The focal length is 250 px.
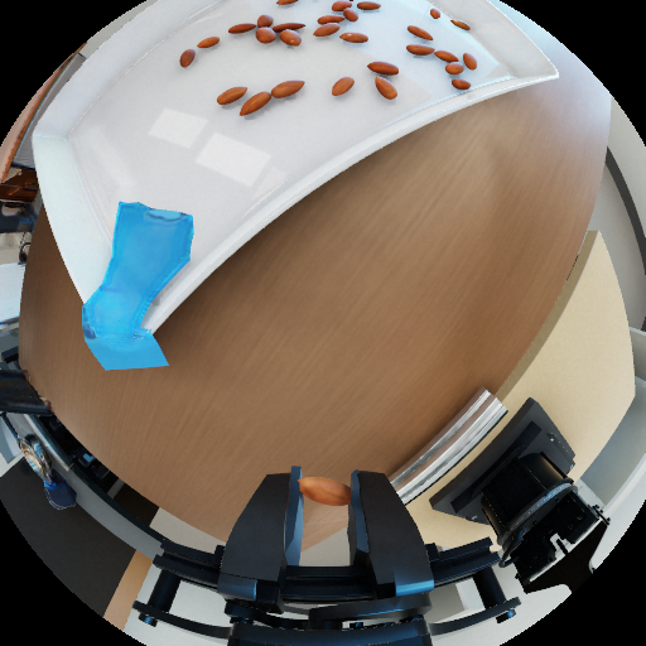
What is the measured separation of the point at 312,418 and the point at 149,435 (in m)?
0.145

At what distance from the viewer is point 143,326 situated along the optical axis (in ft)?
0.409

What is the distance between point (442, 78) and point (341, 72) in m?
0.072

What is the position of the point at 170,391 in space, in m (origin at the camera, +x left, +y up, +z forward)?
(0.110, -0.050, 0.156)

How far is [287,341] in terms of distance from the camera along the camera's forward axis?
0.485ft

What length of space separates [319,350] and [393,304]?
0.166 ft

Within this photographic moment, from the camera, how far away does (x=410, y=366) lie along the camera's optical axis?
15.3cm

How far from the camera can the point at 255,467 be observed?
0.563 feet

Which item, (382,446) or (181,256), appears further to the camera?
(382,446)

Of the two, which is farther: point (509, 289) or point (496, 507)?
point (496, 507)

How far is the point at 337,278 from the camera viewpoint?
14.0 cm

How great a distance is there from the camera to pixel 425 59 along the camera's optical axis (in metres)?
0.099

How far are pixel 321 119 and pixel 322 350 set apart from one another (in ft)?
0.457

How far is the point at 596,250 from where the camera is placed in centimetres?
16.5

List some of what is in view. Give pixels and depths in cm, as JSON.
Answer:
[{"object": "silver aluminium bar", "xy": [487, 415], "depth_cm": 14.1}, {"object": "brown almond", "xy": [250, 109], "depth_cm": 10.6}]

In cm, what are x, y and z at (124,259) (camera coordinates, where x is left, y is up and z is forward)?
(13.0, 4.2, 12.7)

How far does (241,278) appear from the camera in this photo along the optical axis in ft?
0.456

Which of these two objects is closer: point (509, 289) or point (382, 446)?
point (509, 289)
